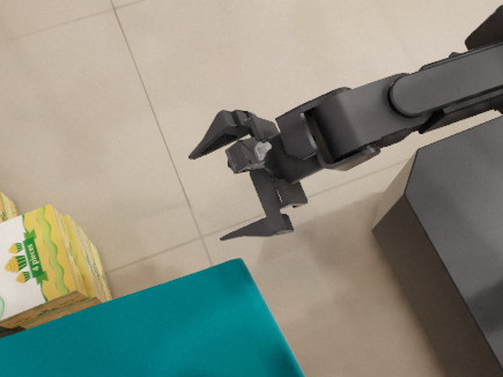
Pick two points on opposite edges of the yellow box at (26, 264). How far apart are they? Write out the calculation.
Actual span: about 15.1 cm
Edge pixels: (12, 218), (42, 316)
Span in the image = sqrt((42 - 12)^2 + (316 - 218)^2) = 102 px
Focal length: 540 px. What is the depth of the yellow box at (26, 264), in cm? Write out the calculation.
Distance from the camera = focal length * actual span / span in the image = 540 * 15.1 / 102 = 79.9 cm
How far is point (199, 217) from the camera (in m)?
1.085
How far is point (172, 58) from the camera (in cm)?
122.3
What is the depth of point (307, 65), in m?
1.225
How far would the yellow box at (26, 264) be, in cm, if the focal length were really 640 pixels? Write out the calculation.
Distance from the camera = focal length * actual span / span in the image = 640 * 15.1 / 102 = 94.7 cm
